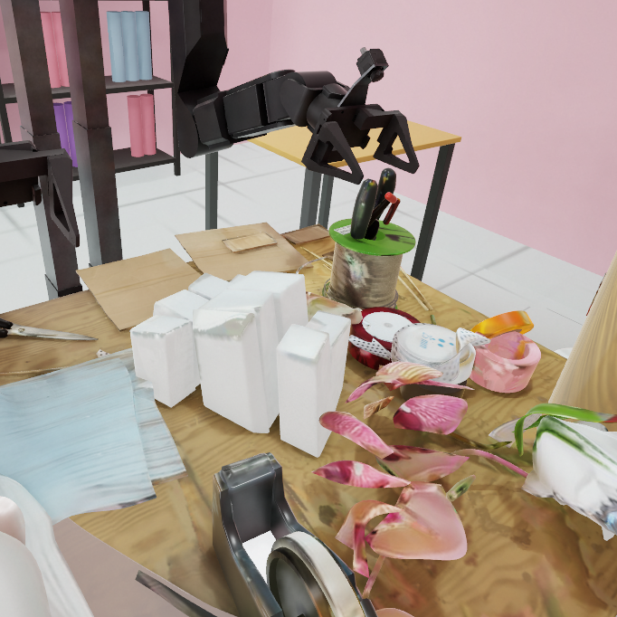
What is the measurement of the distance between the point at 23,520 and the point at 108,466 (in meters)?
0.093

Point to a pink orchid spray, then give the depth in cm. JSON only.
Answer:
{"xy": [416, 512], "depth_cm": 37.3}

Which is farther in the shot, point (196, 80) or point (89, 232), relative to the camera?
point (89, 232)

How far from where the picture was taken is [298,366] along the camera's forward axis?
46.1cm

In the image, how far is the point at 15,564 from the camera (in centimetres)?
27.1

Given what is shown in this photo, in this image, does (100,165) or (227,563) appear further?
(100,165)

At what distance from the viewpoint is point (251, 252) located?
0.793 meters

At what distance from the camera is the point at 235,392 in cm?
48.8

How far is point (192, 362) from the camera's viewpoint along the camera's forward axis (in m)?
0.526

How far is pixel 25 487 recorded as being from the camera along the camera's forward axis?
1.250 feet

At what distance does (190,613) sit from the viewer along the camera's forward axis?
343 millimetres

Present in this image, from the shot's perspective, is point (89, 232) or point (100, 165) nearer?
point (100, 165)

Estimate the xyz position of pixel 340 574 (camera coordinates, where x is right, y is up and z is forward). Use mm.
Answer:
(15, -132, 276)

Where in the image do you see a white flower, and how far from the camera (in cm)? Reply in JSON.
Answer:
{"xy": [579, 463], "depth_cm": 41.0}

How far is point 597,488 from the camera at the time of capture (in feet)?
1.306

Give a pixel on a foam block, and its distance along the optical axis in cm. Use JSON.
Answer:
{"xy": [243, 349], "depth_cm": 45.9}

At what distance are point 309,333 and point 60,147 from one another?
66.7 centimetres

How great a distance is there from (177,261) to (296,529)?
1.572 feet

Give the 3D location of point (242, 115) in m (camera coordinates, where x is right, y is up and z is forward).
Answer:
(-0.106, 0.307, 0.837)

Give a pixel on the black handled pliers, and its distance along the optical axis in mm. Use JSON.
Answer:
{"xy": [374, 194], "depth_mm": 605}

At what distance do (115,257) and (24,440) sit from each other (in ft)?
2.285
